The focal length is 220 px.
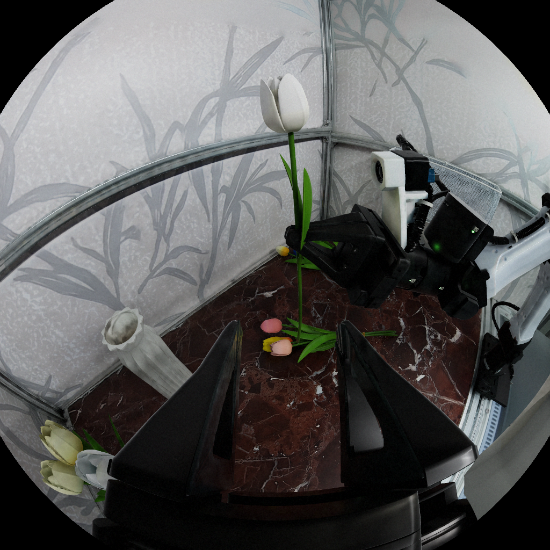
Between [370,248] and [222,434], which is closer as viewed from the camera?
[222,434]

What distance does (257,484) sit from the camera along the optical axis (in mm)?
262

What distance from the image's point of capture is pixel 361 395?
0.081 metres

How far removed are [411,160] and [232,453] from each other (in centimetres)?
21.8

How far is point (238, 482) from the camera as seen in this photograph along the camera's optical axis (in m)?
0.264

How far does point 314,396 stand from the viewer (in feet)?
1.281

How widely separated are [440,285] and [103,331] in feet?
1.454

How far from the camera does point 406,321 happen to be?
1.657 ft

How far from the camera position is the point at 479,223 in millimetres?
146

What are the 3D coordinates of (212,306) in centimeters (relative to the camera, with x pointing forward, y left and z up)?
(57.7, 16.9, -8.5)

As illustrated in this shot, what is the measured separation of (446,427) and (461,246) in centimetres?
21.1

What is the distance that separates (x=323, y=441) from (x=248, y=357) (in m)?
0.243

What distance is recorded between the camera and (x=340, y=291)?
0.600m

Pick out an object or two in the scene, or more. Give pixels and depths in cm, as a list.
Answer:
- white wire mesh basket (491, 214): 36.7 cm
- white ribbed vase (144, 362): 25.8 cm
- flowers (315, 340): 43.1 cm
- white tulip (283, 106): 11.2 cm

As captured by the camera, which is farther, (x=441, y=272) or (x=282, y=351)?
(x=282, y=351)

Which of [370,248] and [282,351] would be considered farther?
[282,351]

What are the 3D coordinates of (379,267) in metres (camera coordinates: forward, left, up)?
(0.178, -0.092, 0.006)

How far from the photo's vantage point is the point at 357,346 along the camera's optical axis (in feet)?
0.249
